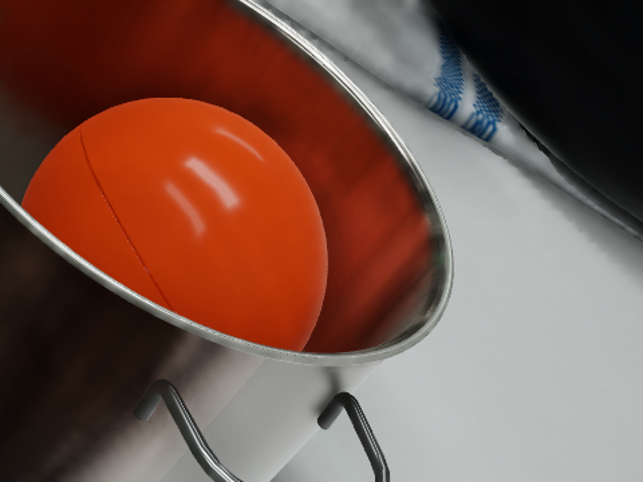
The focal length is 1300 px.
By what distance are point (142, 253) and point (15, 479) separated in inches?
1.70

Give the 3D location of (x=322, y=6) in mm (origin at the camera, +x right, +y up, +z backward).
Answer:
(0, 72, -399)

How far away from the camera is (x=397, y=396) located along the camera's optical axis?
29.6cm

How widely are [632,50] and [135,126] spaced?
0.687 ft

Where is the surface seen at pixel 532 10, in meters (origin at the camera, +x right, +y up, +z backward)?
(0.065, 0.071, -0.400)

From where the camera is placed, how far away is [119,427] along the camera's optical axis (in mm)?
178

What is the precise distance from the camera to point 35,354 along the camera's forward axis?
6.75 inches

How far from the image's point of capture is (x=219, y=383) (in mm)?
174

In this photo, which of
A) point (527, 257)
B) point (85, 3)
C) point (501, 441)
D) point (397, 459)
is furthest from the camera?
point (527, 257)

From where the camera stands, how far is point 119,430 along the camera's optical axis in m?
0.18

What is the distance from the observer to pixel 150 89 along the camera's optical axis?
0.813 ft

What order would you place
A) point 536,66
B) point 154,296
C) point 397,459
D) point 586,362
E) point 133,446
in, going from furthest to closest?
1. point 536,66
2. point 586,362
3. point 397,459
4. point 154,296
5. point 133,446

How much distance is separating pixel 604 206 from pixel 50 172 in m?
0.25

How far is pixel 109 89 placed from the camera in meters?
0.25

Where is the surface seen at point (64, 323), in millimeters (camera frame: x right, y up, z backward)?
(-33, -11, -168)

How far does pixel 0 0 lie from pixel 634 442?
0.20 metres

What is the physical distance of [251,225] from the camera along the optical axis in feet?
0.70

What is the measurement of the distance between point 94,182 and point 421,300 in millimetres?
57

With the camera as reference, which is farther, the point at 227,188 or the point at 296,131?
the point at 296,131

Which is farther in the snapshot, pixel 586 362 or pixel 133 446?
pixel 586 362

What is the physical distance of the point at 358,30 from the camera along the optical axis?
15.81 inches

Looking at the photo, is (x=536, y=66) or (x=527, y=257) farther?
(x=536, y=66)

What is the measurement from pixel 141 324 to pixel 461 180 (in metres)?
0.23
